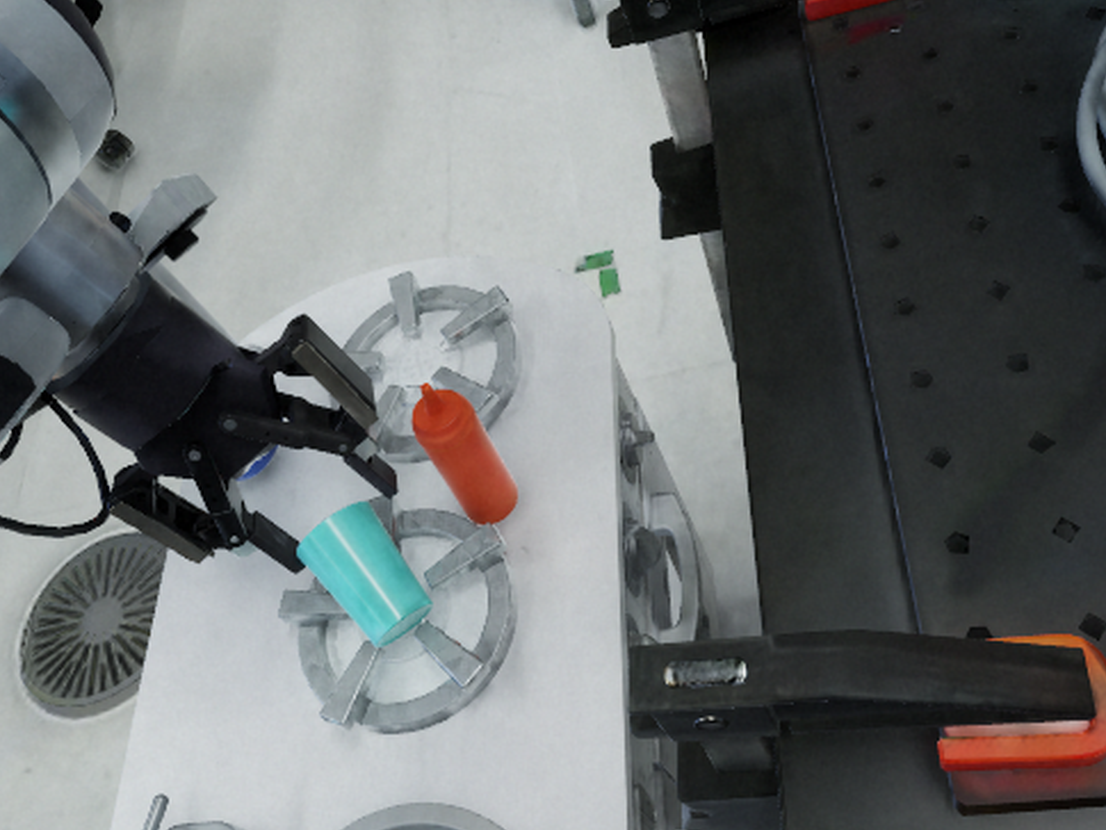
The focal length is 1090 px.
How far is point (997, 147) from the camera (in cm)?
33.7
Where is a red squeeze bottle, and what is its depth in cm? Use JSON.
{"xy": [495, 486], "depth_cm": 61.8}
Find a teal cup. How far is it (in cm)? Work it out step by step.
Position in the image: (350, 559)
Endpoints: (325, 519), (412, 628)
Size in the image = sqrt((412 - 325)^2 + (628 - 519)^2) = 139 px
Actual size ≈ 7.6 cm
Depth = focal length * actual size / size in the image = 1090 * 7.6 / 139 = 59.6 cm
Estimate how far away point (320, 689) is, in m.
0.609
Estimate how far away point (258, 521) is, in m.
0.594
